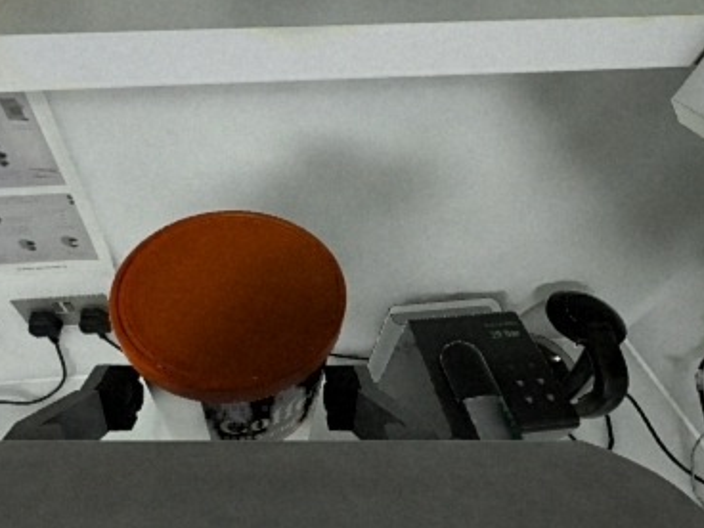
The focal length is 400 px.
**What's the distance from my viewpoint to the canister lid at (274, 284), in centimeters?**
12.9 cm.

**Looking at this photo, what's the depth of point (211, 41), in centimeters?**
14.8 cm.

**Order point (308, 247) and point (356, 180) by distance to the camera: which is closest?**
Point (308, 247).

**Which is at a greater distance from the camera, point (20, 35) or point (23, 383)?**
Point (23, 383).

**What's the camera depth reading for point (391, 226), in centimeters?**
61.4 cm.

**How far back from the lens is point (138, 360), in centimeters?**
9.8 cm.

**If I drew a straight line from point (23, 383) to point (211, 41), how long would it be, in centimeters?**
84.8 cm.

